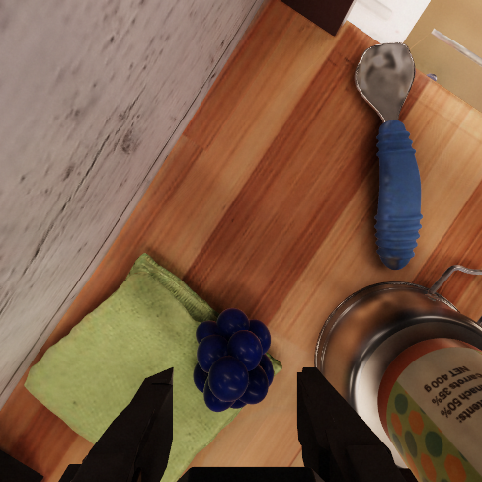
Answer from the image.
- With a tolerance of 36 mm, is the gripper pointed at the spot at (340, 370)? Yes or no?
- no
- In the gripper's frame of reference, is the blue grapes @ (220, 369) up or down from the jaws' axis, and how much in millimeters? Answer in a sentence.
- In the wrist view, the vertical jog that puts the tool tip in line with the blue grapes @ (220, 369) is 8 mm up.
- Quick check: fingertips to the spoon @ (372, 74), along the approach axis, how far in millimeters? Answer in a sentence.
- In the gripper's forward direction, the gap from the tips to the spoon @ (372, 74) measures 47 mm.
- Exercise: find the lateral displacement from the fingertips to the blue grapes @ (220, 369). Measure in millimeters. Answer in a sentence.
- The side-to-side move that centers the gripper on the blue grapes @ (220, 369) is 6 mm left.
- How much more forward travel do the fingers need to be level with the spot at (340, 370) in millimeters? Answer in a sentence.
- Measured along the approach axis, the fingertips are short of the spot at (340, 370) by 28 mm.
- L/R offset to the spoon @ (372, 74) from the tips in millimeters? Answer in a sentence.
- Seen from the wrist camera, the spoon @ (372, 74) is offset from the fingertips by 83 mm right.
